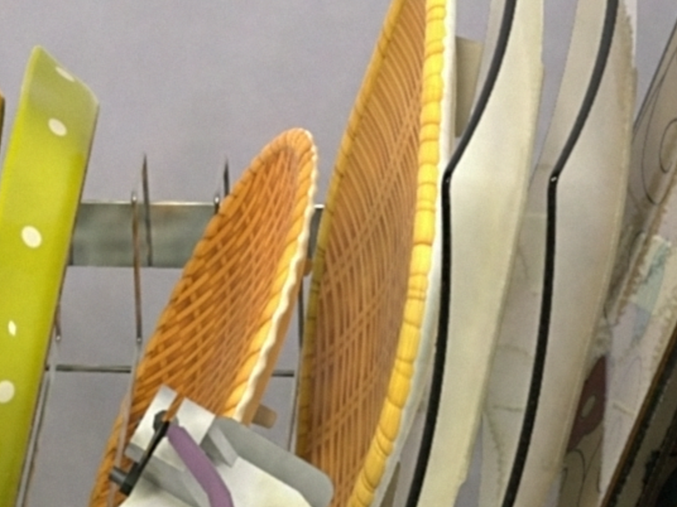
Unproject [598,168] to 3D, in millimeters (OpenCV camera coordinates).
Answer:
(79, -26, 1486)

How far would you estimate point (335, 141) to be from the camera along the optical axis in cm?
189.6

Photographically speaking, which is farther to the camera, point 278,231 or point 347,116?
point 347,116

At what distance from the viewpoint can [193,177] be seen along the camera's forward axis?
191.9 cm

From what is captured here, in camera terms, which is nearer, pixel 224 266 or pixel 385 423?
pixel 385 423

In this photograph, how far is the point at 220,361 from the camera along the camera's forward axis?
1682mm

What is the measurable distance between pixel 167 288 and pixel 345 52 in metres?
0.142

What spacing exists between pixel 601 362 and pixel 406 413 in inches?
6.60

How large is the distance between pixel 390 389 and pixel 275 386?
0.449 m

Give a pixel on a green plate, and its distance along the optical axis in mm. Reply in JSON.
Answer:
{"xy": [56, 153], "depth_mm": 1583}

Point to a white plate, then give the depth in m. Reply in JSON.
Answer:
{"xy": [552, 361], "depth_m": 1.499}

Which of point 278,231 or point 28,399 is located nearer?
point 28,399

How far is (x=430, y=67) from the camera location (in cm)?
156.4

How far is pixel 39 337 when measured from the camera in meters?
1.561

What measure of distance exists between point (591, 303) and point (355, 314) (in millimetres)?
202

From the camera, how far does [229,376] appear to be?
165.9 centimetres

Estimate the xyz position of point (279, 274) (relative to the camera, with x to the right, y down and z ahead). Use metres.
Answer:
(-0.019, 0.007, 1.576)

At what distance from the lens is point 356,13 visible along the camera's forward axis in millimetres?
1859

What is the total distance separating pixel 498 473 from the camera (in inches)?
65.24
